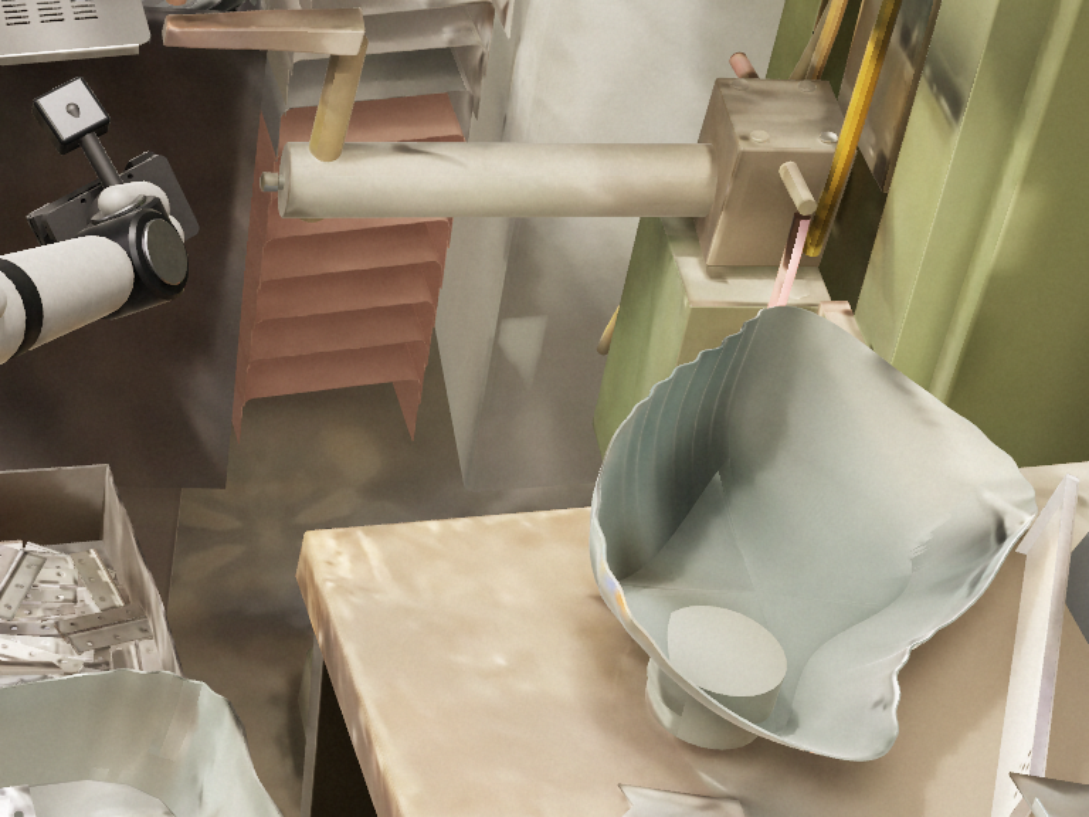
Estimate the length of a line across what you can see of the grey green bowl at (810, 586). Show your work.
Actual span ≈ 27.2 cm
Edge pixels: (611, 439), (929, 639)
Span in pixels = √((929 - 611)² + (639 - 439)²) = 376 px
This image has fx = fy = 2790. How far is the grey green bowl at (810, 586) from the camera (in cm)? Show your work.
Distance = focal length × actual span / span in pixels = 2790 × 27.2 / 376 = 201.8 cm
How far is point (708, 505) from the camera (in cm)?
202.5
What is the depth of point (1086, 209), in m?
2.154
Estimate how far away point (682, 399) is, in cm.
197.2
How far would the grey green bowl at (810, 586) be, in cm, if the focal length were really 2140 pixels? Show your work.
Distance = focal length × actual span / span in pixels = 2140 × 27.2 / 376 = 154.8 cm
